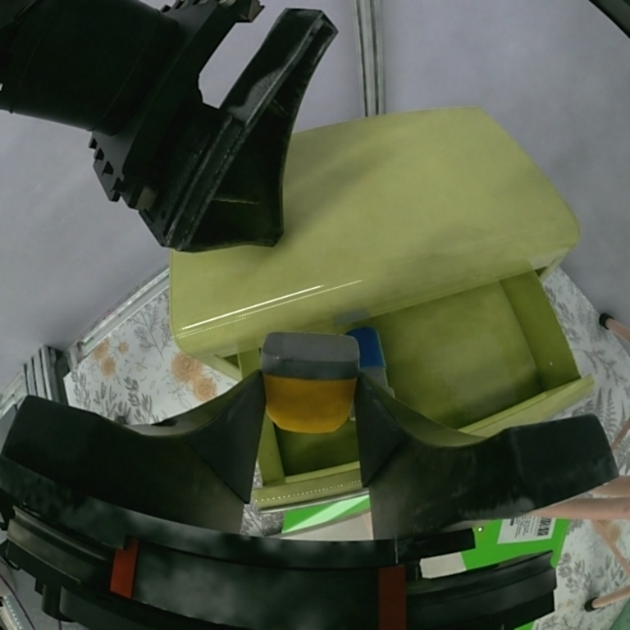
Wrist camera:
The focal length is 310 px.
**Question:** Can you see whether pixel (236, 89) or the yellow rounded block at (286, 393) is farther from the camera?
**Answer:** yellow rounded block at (286, 393)

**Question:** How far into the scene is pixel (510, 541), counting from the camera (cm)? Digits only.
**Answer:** 21.3

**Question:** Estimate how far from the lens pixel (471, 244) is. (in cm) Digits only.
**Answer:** 15.8

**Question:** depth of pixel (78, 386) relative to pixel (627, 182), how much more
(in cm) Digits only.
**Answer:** 19.4

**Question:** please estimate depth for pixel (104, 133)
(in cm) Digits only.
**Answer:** 8.7

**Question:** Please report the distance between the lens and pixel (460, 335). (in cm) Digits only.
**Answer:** 23.9

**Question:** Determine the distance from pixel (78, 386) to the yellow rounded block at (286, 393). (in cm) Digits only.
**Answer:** 42.6

